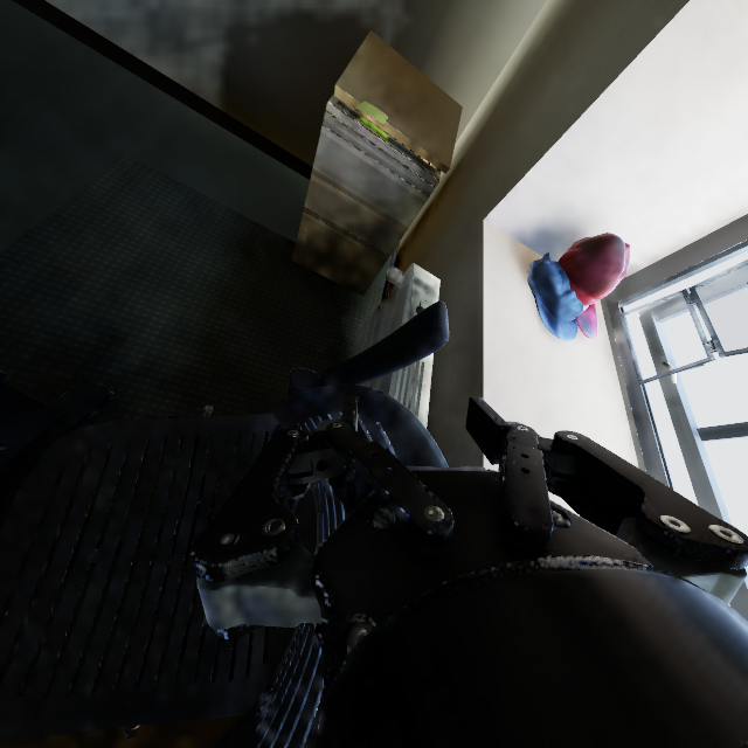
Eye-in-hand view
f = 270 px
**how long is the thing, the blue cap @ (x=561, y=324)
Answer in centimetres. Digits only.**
23.5

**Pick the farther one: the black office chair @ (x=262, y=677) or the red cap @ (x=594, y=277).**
red cap

